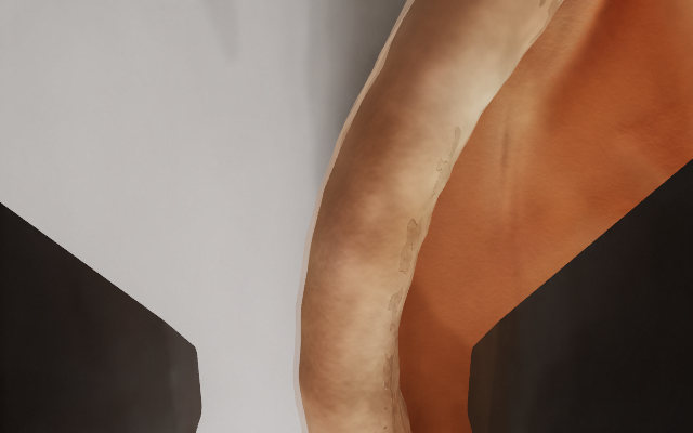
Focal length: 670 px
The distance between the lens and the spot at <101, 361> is 2.5 inches.
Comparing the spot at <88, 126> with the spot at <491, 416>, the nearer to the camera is the spot at <491, 416>.
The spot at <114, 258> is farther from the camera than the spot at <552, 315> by 4.2 inches.
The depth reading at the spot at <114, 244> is 6.6 inches.
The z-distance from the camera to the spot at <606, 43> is 5.8 inches.
